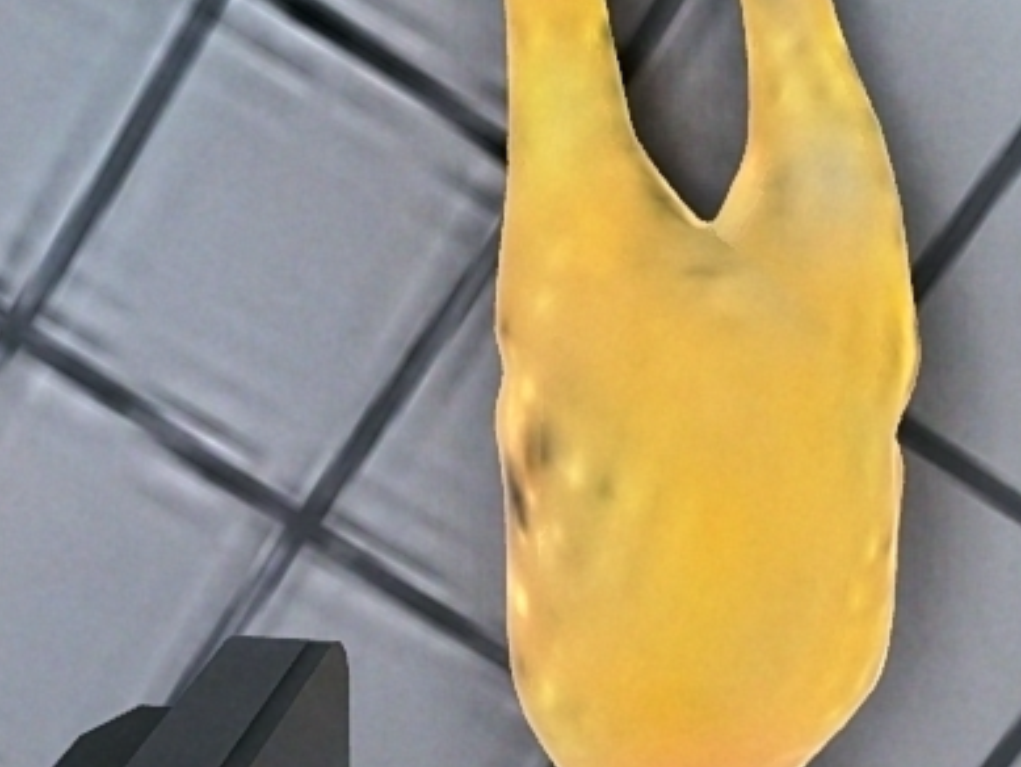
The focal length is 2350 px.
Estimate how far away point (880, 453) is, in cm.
22.2
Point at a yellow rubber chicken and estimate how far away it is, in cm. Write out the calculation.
Position in the image: (730, 408)
Opposite edges: (496, 409), (910, 396)
Apparent size = sqrt((910 - 496)^2 + (409 - 396)^2) = 414 px
Physical size: about 4.0 cm
Depth = focal length * physical size / apparent size = 2350 * 4.0 / 414 = 22.7 cm
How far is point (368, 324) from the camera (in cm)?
24.8
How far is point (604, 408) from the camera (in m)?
0.214
